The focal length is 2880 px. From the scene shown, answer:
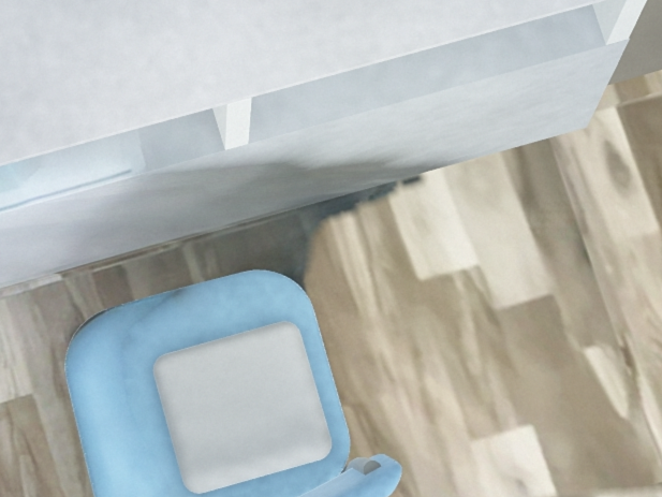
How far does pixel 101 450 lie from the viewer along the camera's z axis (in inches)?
169.96

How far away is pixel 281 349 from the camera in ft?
14.151

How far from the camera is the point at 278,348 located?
14.153 ft

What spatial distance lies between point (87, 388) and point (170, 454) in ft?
0.526

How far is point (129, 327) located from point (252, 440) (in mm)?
271

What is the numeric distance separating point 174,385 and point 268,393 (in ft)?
0.466

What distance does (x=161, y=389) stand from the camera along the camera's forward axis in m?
4.310

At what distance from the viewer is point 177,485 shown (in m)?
4.310

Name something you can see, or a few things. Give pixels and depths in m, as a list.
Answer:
- pale grey square (230, 389): 4.298 m

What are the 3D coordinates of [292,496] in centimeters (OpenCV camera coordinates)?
(-5.7, 36.9, 428.0)

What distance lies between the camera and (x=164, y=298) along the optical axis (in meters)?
4.401

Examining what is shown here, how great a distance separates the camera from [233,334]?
172.35 inches

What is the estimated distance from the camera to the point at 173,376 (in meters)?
4.306

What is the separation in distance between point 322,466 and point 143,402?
0.290 metres

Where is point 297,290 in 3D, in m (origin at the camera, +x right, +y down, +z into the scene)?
(-0.051, 0.064, 4.388)
